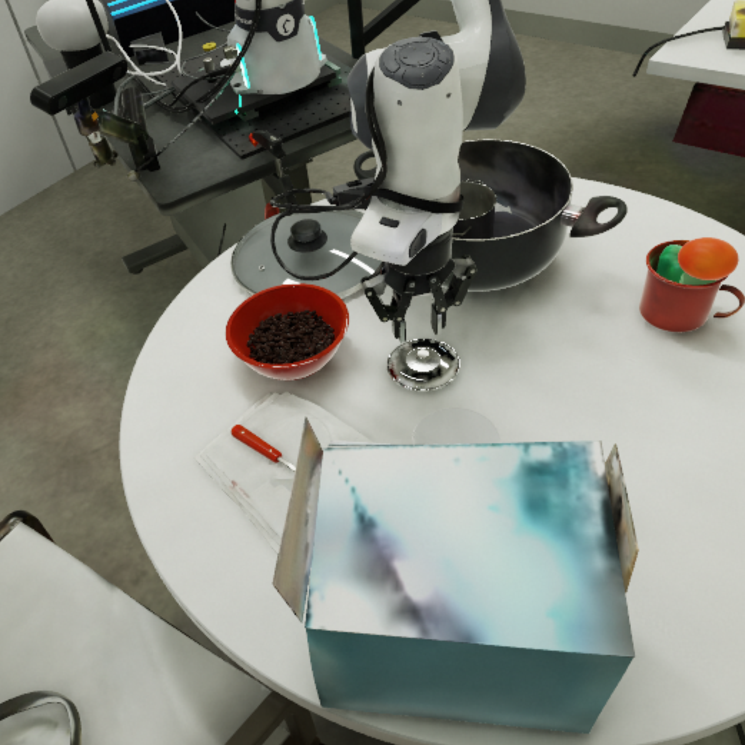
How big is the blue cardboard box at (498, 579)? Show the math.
Real size ≈ 25.7 cm
Endpoints: (276, 561), (627, 590)
Apparent size = √((627 − 276)² + (590 − 561)²) = 352 px
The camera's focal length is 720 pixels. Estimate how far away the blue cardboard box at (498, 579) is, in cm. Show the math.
Distance = focal length × real size / apparent size = 720 × 25.7 / 352 = 52.6 cm
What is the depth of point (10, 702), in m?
0.841
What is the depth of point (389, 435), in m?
0.859
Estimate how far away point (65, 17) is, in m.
1.337
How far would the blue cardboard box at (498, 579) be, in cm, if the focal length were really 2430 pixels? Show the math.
Distance = focal length × real size / apparent size = 2430 × 25.7 / 352 = 177.4 cm
